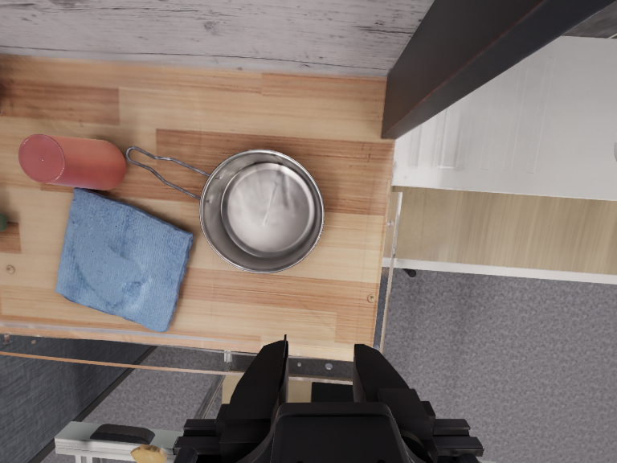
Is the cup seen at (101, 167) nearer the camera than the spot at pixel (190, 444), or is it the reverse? spot at pixel (190, 444)
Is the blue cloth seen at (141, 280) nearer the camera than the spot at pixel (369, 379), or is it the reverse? spot at pixel (369, 379)
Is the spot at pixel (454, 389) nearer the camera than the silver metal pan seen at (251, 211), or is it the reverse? silver metal pan seen at (251, 211)
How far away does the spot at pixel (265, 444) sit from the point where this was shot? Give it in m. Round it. 0.07
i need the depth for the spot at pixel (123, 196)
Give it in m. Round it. 0.24
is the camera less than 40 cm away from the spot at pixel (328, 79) yes
